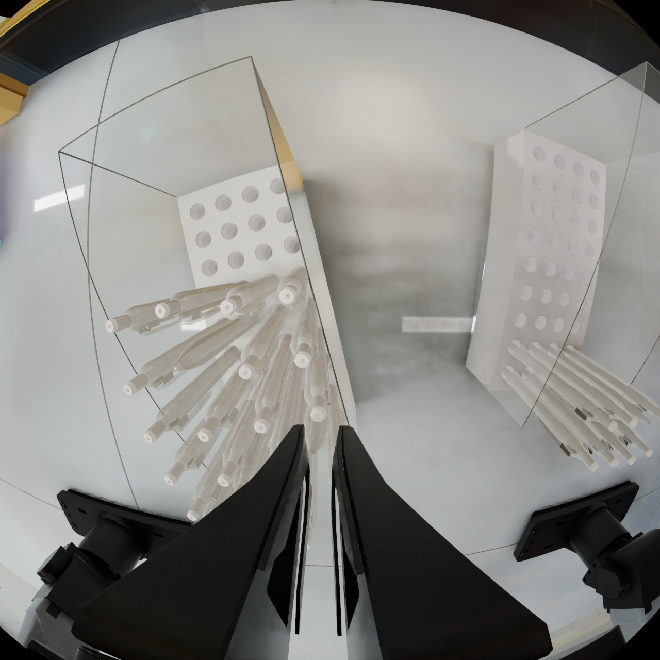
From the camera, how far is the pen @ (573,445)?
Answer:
11.1cm.
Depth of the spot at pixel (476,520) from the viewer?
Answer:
26.3cm.
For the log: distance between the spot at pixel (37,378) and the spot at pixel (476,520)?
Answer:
48.9cm.
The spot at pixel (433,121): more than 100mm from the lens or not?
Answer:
Yep.
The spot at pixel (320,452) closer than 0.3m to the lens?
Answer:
Yep.
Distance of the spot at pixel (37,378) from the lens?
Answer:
24.1cm.
